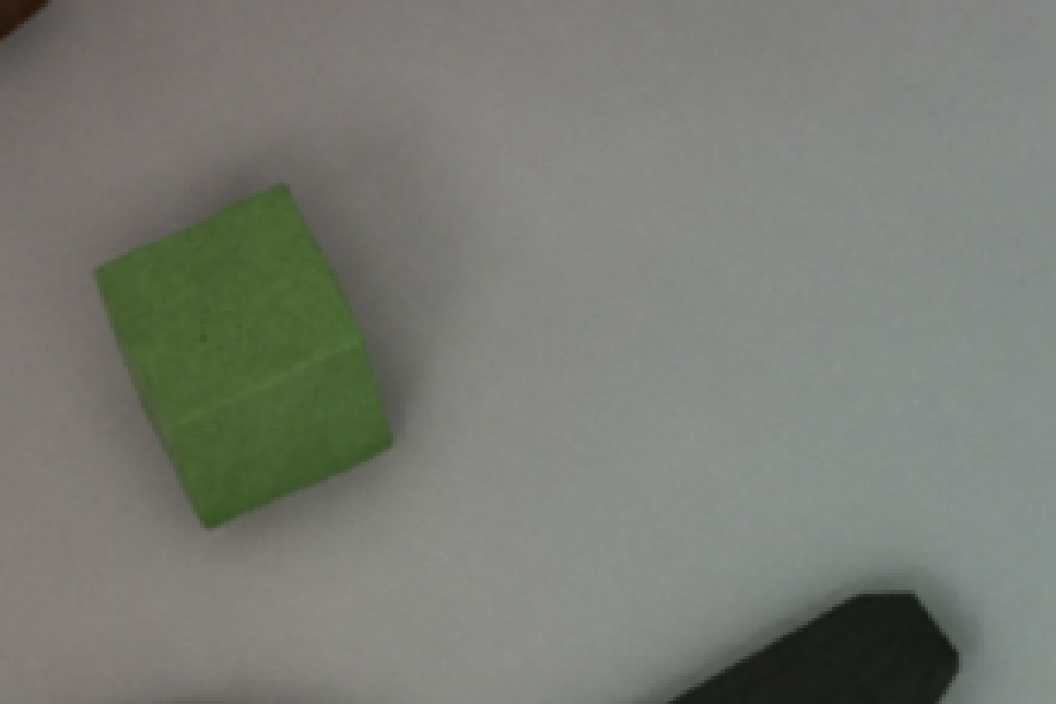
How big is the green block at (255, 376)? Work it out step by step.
True size ≈ 4.6 cm
Endpoints: (186, 227), (306, 486)
Size in pixels = sqrt((306 - 186)^2 + (486 - 227)^2) = 285 px
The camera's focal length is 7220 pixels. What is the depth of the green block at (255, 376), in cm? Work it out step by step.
Depth = focal length * true size / size in pixels = 7220 * 4.6 / 285 = 116.5 cm
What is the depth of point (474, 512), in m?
1.169
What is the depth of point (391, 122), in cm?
120.6
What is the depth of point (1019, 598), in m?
1.155
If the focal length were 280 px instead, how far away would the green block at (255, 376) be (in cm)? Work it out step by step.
Depth = focal length * true size / size in pixels = 280 * 4.6 / 285 = 4.5 cm
